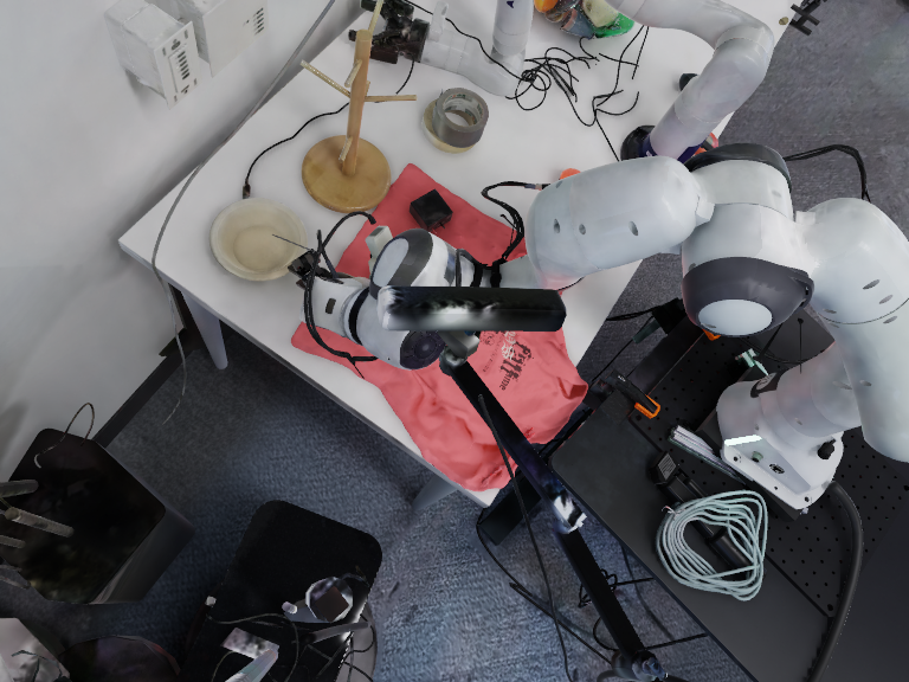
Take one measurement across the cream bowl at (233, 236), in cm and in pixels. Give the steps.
Real span: about 15.9 cm
Edge pixels: (209, 239), (307, 239)
Span in pixels = 307 - 209 = 98 px
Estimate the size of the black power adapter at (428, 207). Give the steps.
Real span: about 6.5 cm
Edge pixels: (420, 196), (441, 226)
Span in pixels = sqrt((441 - 420)^2 + (226 - 196)^2) = 37 px
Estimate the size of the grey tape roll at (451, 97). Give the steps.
Real span: about 11.2 cm
Edge pixels: (449, 144), (469, 90)
Span in pixels = sqrt((469 - 449)^2 + (144 - 90)^2) = 58 px
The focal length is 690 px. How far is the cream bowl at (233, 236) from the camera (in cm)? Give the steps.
Depth = focal length * real span / span in pixels = 690 * 15.9 / 98 = 111.9 cm
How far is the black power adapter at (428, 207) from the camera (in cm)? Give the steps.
Depth = focal length * real span / span in pixels = 690 * 6.5 / 37 = 121.2 cm
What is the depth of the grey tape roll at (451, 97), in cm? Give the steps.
Depth = focal length * real span / span in pixels = 690 * 11.2 / 58 = 133.2 cm
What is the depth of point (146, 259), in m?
1.151
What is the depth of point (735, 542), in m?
1.083
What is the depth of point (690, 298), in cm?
68.8
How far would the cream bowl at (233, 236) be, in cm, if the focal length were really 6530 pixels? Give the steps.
Depth = focal length * real span / span in pixels = 6530 * 15.9 / 98 = 1059.5 cm
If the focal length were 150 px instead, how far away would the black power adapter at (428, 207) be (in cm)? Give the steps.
Depth = focal length * real span / span in pixels = 150 * 6.5 / 37 = 26.4 cm
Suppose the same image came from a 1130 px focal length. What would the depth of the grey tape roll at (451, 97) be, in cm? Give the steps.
Depth = focal length * real span / span in pixels = 1130 * 11.2 / 58 = 218.2 cm
